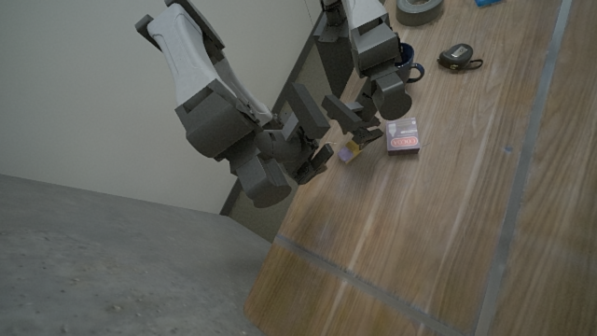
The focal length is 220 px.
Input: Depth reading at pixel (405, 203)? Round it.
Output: Around 55 cm.
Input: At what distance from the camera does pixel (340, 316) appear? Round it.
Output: Around 52 cm.
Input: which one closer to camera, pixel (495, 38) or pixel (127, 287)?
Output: Pixel (127, 287).
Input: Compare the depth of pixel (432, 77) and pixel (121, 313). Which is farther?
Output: Pixel (432, 77).
